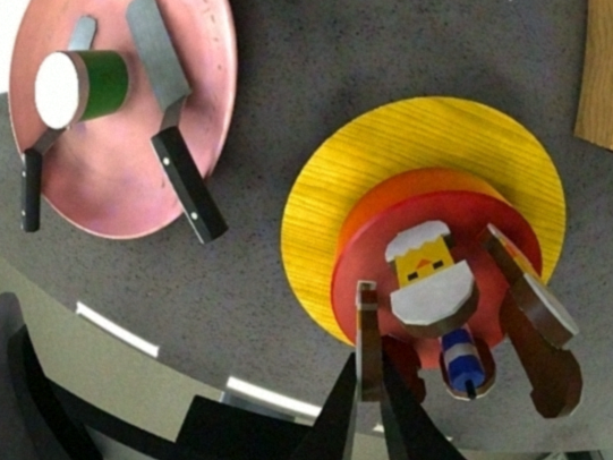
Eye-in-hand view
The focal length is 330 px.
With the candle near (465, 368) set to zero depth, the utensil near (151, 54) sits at 9cm.
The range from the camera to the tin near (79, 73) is 15cm.
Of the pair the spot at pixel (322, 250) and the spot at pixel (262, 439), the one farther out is the spot at pixel (262, 439).
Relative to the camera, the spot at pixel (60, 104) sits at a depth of 15cm.
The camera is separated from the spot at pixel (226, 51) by 18cm.
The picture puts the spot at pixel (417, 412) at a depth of 8cm.
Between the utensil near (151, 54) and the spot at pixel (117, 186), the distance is 11cm.
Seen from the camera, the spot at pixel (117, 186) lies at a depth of 24cm.
